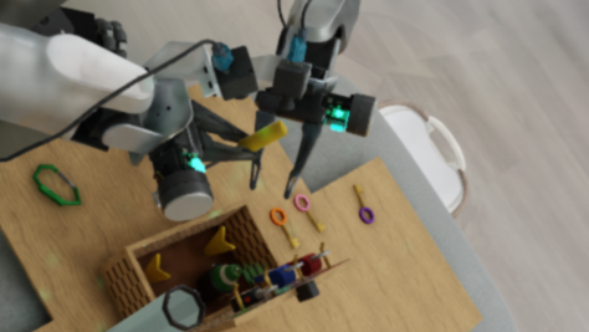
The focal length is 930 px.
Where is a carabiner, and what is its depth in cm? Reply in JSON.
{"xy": [57, 199], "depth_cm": 95.2}
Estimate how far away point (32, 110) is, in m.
0.687
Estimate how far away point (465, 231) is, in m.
1.888
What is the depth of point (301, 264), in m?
0.883
